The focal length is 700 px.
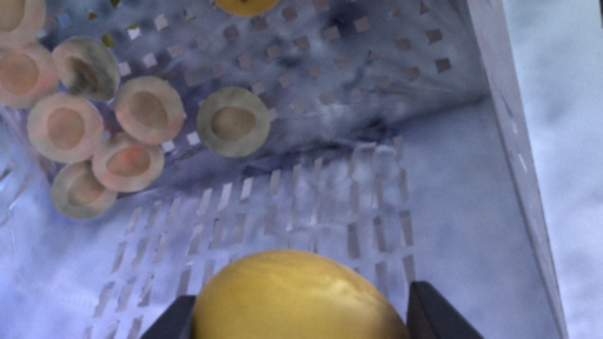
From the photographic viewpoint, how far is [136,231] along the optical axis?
0.48m

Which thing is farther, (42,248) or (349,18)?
(42,248)

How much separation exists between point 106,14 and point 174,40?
0.147 ft

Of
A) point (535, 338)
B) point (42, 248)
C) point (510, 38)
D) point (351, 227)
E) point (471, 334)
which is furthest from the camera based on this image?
point (42, 248)

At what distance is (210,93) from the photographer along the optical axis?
47.0cm

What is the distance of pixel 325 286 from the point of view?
105 mm

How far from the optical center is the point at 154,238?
1.541 ft

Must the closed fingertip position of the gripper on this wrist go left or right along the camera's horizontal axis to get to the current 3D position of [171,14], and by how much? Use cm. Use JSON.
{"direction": "left", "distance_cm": 8.2}

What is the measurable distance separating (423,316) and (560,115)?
0.263 ft

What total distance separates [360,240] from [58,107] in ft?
0.73

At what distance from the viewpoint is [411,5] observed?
0.42m

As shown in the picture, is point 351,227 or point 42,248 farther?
point 42,248

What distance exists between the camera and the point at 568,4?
0.472ft

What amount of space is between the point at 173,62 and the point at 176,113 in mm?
33

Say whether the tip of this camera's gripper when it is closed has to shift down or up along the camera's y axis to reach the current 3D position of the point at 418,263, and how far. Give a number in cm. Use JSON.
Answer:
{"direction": "down", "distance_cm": 2.4}

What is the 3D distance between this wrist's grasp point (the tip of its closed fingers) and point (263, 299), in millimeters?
17

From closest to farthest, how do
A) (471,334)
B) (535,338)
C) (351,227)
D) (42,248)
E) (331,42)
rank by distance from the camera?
(471,334)
(535,338)
(351,227)
(331,42)
(42,248)

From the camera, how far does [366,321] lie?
0.10 meters

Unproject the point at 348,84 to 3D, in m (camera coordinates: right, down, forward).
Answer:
(0.031, -0.056, 0.459)

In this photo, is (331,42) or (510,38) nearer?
(510,38)

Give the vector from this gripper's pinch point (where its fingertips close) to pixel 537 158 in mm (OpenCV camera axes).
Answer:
(56, -27, 50)

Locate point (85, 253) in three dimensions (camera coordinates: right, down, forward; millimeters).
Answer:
(-151, 59, 488)

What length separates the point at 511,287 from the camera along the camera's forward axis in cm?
33.1

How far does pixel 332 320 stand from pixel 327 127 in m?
0.38

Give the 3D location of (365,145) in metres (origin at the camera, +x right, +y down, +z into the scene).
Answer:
(0.043, -0.016, 0.464)

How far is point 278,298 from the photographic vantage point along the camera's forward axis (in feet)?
0.33

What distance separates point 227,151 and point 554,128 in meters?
0.32
